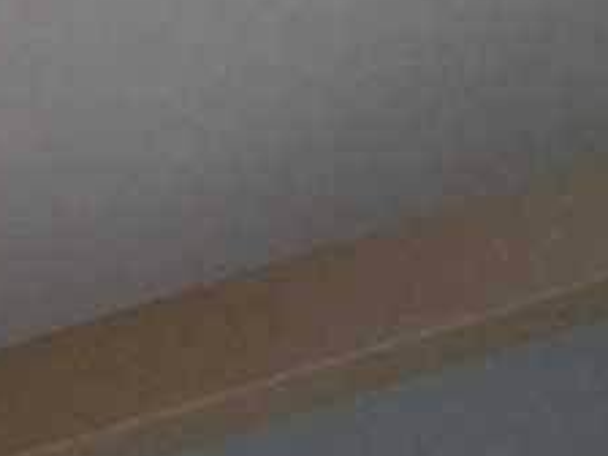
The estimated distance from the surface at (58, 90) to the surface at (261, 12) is 2.0 cm.
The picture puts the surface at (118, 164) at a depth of 41.4 cm.
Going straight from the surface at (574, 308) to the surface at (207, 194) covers 4.5 cm.
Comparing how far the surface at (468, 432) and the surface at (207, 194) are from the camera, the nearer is the surface at (207, 194).
